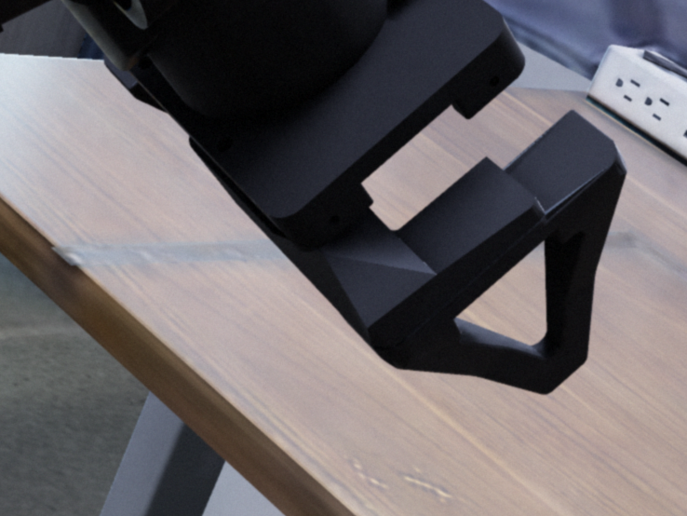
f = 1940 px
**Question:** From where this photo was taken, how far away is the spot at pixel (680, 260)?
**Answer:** 122.6 centimeters

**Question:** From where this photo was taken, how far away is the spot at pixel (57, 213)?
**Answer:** 92.0 centimeters

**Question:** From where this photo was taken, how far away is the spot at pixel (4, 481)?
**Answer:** 236.4 centimeters

